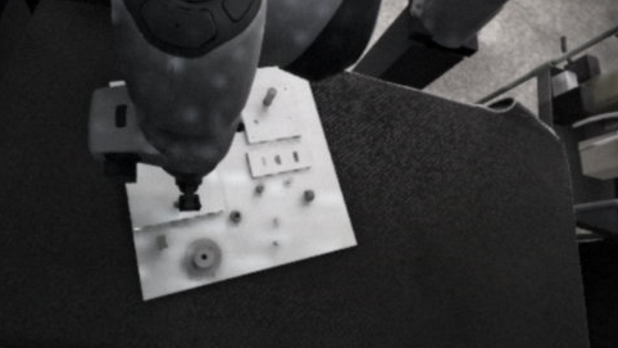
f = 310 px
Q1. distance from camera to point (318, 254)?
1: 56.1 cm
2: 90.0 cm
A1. 1

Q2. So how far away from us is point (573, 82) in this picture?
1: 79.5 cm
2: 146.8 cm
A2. 2

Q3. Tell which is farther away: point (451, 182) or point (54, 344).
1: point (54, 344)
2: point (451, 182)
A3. 2

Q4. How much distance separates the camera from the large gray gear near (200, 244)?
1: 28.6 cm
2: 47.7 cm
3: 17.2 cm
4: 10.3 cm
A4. 2

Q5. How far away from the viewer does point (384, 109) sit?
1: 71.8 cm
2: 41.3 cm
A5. 1

